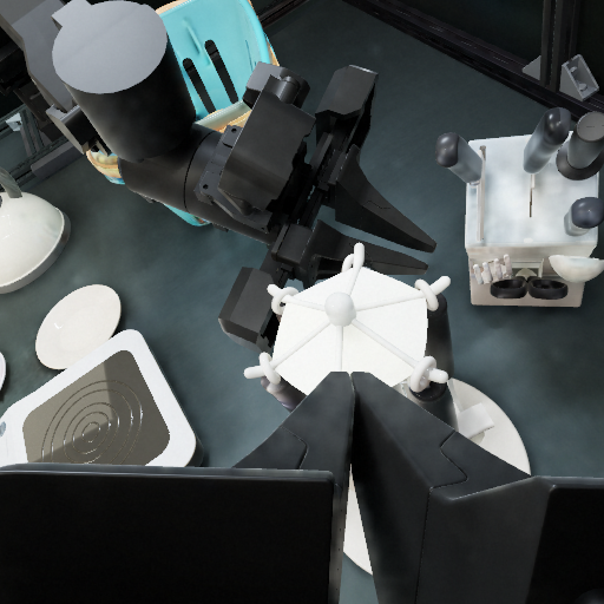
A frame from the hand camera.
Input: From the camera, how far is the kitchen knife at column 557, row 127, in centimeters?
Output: 23.5 centimeters or so.
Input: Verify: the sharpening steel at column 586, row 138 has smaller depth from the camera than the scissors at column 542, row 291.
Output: Yes
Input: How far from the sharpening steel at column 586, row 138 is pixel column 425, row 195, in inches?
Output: Roughly 9.6 inches in a straight line.
